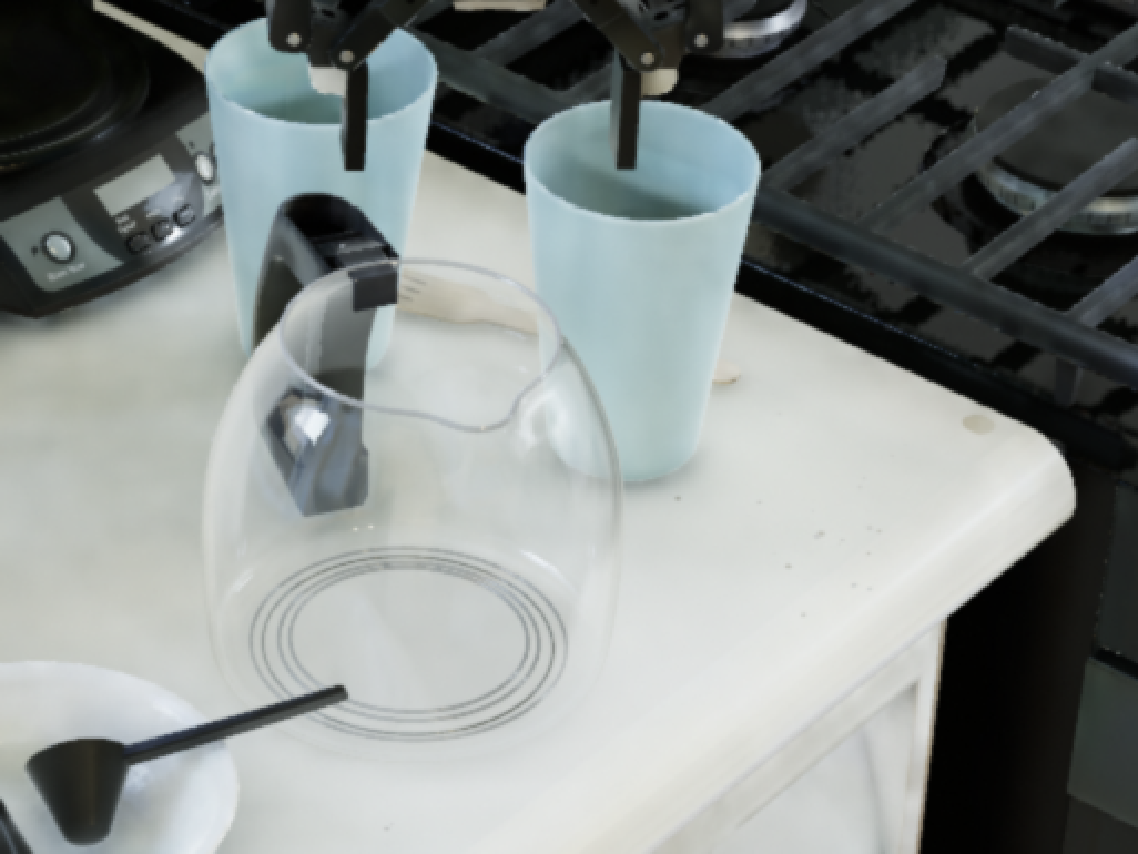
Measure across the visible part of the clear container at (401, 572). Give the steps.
Real size: about 17.8 cm
Edges: (351, 756), (486, 268)
Apparent size = sqrt((486 - 351)^2 + (756 - 268)^2) = 506 px
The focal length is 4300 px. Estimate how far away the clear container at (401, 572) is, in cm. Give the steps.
Distance = focal length * real size / apparent size = 4300 * 17.8 / 506 = 151.3 cm
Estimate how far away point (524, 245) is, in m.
1.79
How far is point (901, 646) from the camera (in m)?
1.62
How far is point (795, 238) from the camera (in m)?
1.76
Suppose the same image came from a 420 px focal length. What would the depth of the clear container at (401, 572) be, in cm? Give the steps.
Distance = focal length * real size / apparent size = 420 * 17.8 / 506 = 14.8 cm
